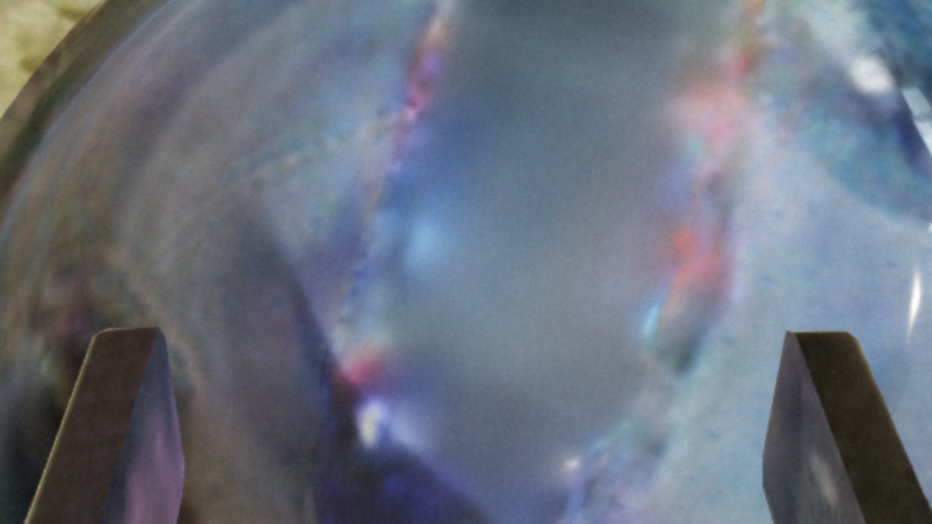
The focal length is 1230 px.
[request] What direction, left or right, puts the gripper in line with the spot at pixel (523, 463)?
[reply] right
[request] What left-right shift would put the TCP in line with the spot at pixel (189, 129) in mm?
[reply] 45 to the left
[request] How far forward until the jaws are level with the spot at pixel (523, 463) in mm?
[reply] 70
[request] What's the distance from my viewpoint to the spot at pixel (189, 129) in mm?
[reply] 206
